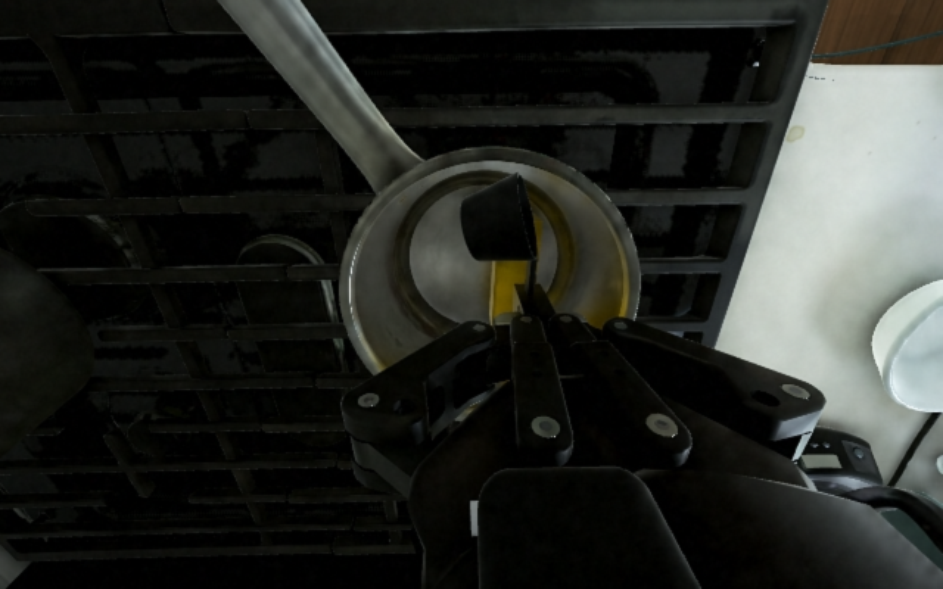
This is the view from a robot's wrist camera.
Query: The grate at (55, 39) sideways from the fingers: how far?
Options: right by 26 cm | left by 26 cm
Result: left by 26 cm
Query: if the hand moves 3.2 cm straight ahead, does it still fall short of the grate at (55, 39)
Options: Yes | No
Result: Yes
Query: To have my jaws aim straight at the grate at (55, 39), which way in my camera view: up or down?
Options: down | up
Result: up
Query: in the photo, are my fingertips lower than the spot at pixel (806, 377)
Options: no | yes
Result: no
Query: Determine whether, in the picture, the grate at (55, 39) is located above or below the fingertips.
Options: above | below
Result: above
